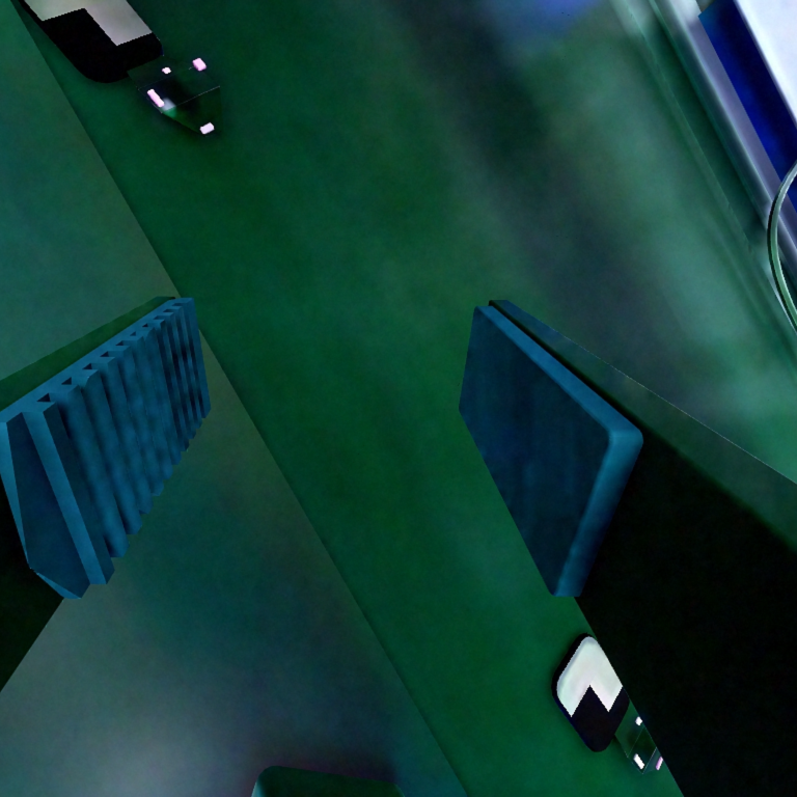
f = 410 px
[request] hand lined up w/ the surface at (184, 104) to within 41 millimeters?
(A) No
(B) Yes
[reply] A
[request] Which way and how far, horizontally and vertically, to line the fingers up with the surface at (575, 713)?
(A) 107 millimeters to the right and 181 millimeters down
(B) 107 millimeters to the right and 181 millimeters up
(C) 107 millimeters to the left and 181 millimeters down
(D) 107 millimeters to the left and 181 millimeters up
[reply] A
[request] Check: the black rounded slab located at (118, 45) lies to the left of the end effector?
(A) Yes
(B) No
[reply] A
